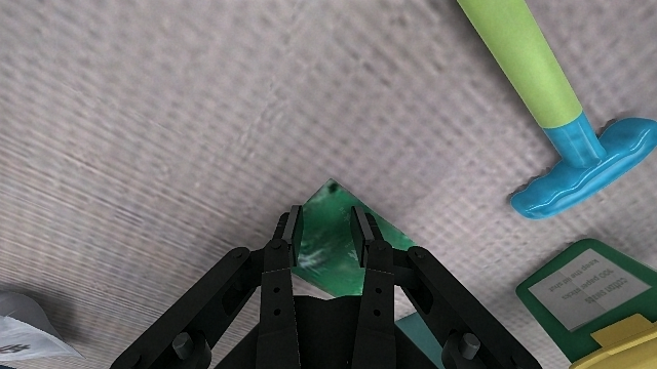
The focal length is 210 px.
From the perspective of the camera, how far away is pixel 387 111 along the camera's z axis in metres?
0.128

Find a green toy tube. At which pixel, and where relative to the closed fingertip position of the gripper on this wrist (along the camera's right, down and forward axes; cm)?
(508, 24), offset (7.9, -9.6, -5.8)

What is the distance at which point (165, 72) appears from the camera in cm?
11.8

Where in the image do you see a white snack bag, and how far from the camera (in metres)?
[15, 334], 0.182 metres

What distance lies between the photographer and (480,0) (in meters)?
0.091

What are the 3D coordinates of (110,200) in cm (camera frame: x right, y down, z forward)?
(-15.8, 1.2, 15.5)

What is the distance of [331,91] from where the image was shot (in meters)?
0.123

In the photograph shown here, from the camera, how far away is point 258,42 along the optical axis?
11.2 cm

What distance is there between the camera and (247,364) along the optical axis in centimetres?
6.7

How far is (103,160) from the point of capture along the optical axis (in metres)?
0.141

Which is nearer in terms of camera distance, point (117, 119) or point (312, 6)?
point (312, 6)

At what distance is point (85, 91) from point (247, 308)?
0.206 meters

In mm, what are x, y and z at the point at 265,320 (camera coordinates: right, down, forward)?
(-22, 47, 74)

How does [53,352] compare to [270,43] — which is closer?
[270,43]

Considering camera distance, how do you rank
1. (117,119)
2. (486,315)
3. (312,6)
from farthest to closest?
1. (117,119)
2. (312,6)
3. (486,315)

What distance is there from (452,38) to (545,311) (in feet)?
0.723

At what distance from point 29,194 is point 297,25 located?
0.219 meters

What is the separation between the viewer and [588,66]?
4.67 inches

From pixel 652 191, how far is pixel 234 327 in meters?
0.372
